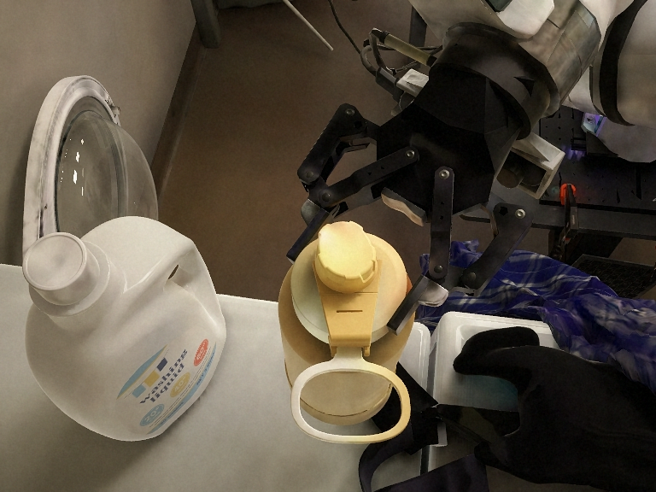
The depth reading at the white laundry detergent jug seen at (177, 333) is sixty-two centimetres.
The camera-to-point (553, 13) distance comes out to forty-one centimetres.
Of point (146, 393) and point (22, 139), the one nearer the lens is point (146, 393).
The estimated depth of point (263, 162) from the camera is two hundred twenty-five centimetres.
